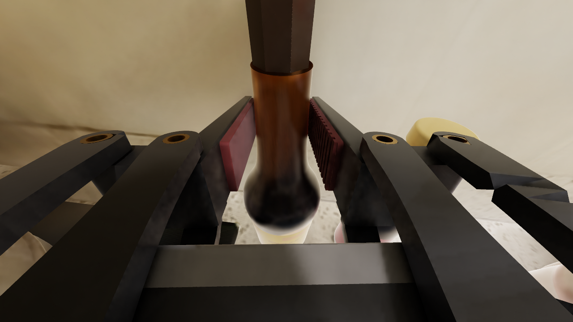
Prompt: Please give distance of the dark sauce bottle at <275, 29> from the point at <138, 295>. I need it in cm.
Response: 7.9 cm

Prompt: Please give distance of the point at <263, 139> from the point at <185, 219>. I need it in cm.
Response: 6.2 cm

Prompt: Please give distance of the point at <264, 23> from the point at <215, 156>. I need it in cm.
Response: 5.3 cm

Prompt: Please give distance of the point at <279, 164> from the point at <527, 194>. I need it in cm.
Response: 9.4 cm

